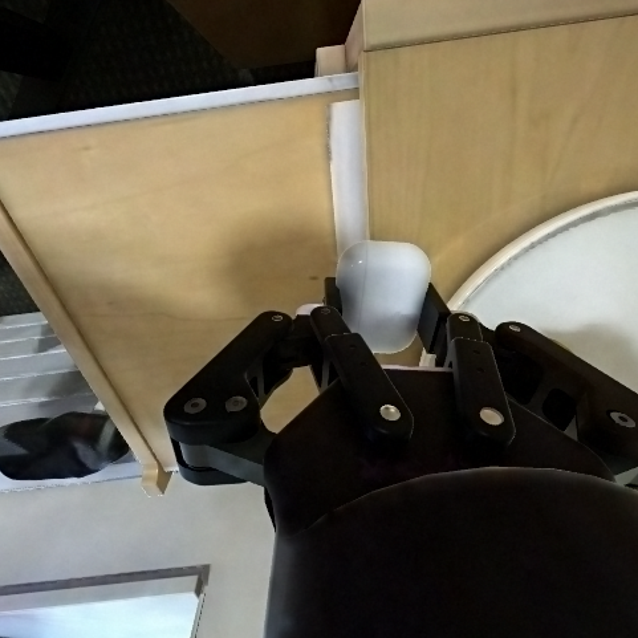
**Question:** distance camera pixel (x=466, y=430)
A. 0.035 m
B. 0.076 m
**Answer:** B

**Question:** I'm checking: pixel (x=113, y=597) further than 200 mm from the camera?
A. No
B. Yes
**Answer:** B

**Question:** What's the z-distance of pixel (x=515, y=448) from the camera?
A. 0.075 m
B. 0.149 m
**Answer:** A

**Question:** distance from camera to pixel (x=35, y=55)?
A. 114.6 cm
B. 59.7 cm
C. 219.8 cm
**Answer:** B

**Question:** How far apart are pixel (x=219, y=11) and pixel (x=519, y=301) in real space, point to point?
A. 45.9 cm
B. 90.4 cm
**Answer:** A

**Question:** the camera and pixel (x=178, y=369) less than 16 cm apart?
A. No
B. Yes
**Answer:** A

